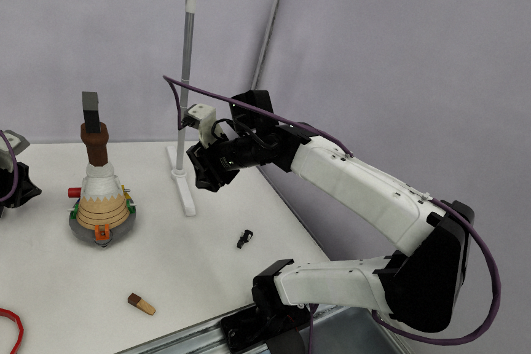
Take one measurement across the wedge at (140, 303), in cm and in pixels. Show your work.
Real size ≈ 5.9 cm
Edge pixels: (129, 296), (154, 312)
Size in pixels = sqrt((154 - 129)^2 + (312 - 296)^2) = 30 px
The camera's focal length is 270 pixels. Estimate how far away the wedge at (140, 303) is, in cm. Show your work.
Depth = focal length * real size / size in pixels = 270 * 5.9 / 30 = 53.1 cm
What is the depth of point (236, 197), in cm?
87.9
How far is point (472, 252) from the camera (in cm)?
48.3
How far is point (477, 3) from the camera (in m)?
0.45
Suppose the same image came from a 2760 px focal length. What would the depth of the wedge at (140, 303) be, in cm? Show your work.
Depth = focal length * real size / size in pixels = 2760 * 5.9 / 30 = 542.8 cm
